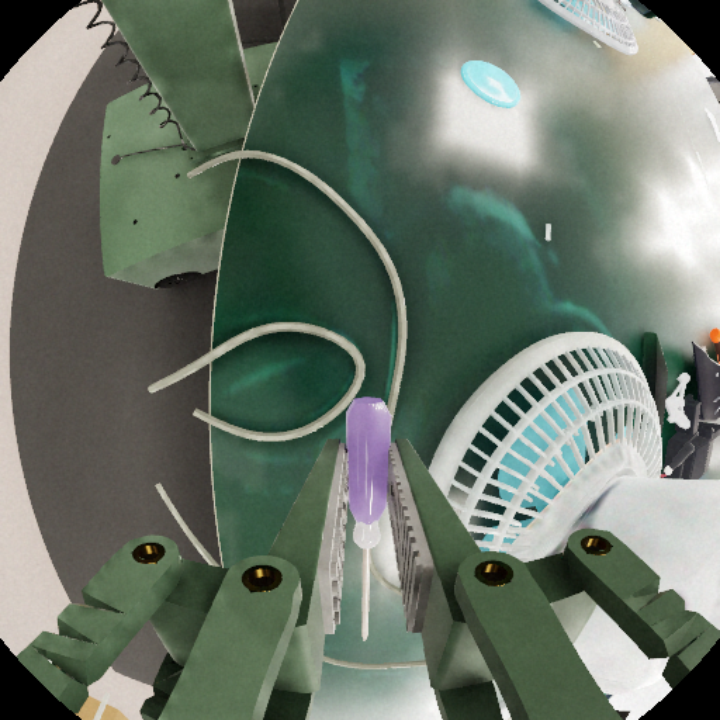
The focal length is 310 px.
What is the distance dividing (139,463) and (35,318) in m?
0.73

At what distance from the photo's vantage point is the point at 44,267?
73.0cm

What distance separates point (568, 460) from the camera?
6.48 inches

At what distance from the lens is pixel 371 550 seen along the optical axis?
0.18 meters

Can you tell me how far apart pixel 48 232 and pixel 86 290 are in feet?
1.25

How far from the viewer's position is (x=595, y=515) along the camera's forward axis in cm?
10.6

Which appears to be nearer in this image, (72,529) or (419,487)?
(419,487)

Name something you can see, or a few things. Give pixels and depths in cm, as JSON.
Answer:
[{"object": "purple handled screwdriver", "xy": [367, 452], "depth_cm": 10.1}, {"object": "white fan", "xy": [611, 476], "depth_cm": 12.1}, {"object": "light blue cap", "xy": [502, 90], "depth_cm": 15.7}]

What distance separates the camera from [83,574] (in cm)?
83.8

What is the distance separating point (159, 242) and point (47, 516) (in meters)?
1.46

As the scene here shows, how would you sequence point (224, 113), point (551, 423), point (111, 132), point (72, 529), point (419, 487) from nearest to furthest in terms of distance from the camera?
point (419, 487), point (551, 423), point (224, 113), point (111, 132), point (72, 529)

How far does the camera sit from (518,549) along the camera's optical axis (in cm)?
13.0

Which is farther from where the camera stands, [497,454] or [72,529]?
[72,529]

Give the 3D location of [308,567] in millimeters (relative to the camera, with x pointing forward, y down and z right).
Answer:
(44, 35, -9)

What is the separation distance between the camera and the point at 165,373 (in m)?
0.85

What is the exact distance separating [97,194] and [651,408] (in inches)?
56.91

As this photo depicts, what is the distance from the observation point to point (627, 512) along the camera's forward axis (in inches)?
3.58

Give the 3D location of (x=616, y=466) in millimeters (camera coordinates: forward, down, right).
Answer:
(125, 58, 141)
